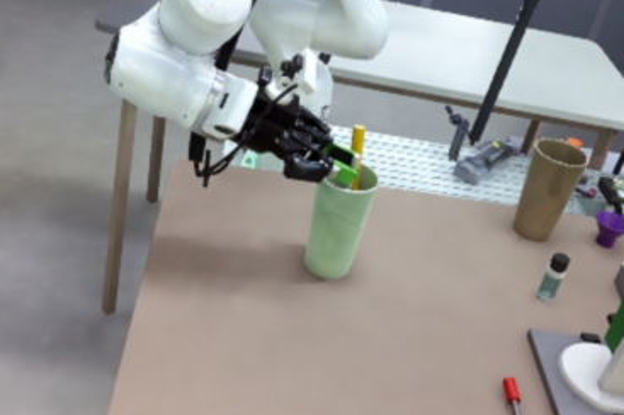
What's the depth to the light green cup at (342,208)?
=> ~1.11 m
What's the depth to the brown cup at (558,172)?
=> ~1.29 m
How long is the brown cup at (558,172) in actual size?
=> ~0.18 m
